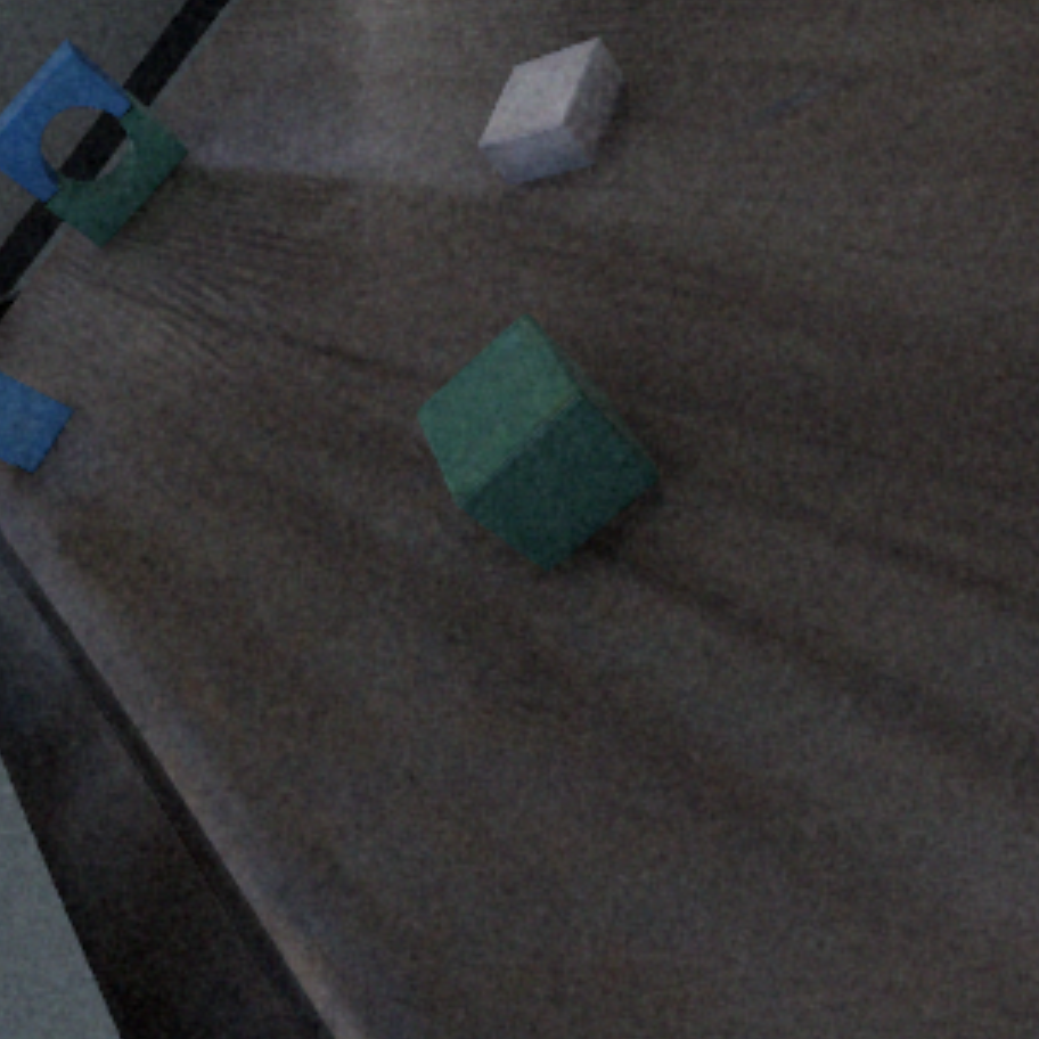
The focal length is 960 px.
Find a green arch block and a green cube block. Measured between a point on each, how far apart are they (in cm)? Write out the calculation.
Green arch block: at (111, 199), depth ≈ 43.8 cm
Green cube block: at (558, 442), depth ≈ 16.6 cm
Difference in the image plane ≈ 23.9 cm
Depth difference = 43.8 − 16.6 = 27.2 cm
Distance = √(difference in the image plane² + depth difference²) = √(23.9² + 27.2²) = 36.2 cm
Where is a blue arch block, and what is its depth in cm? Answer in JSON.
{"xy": [66, 80], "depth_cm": 40.5}
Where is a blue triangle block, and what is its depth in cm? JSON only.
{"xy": [15, 428], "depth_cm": 36.8}
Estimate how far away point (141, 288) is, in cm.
39.6
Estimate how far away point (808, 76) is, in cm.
21.4
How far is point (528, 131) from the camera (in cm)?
24.2
